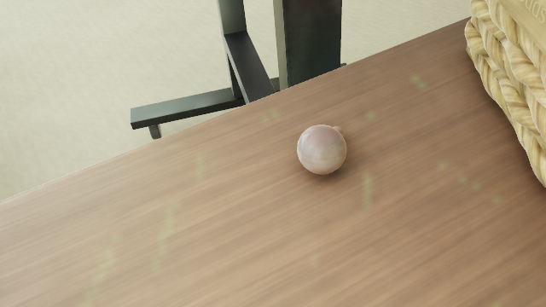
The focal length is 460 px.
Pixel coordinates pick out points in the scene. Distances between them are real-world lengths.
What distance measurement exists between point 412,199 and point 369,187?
3.0 cm

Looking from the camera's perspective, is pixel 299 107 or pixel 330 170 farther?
pixel 299 107

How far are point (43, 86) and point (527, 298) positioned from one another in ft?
5.594

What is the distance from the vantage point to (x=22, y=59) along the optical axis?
179.8 cm

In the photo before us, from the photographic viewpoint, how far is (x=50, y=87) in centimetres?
161.5

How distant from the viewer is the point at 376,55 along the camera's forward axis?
45.2cm

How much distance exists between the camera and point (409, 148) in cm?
34.6

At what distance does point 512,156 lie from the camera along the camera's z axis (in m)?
0.330

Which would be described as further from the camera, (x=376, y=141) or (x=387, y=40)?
(x=387, y=40)

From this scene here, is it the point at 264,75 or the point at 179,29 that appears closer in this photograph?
the point at 264,75

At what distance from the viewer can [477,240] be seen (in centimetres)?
27.9

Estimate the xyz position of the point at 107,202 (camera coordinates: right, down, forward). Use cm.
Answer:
(-12.1, 3.6, 33.3)

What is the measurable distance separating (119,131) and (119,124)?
36 millimetres

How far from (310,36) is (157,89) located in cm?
116.8

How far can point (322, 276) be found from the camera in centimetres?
27.0

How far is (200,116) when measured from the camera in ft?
4.597

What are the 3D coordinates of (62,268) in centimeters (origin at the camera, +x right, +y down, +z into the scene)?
(-13.5, 7.4, 29.2)
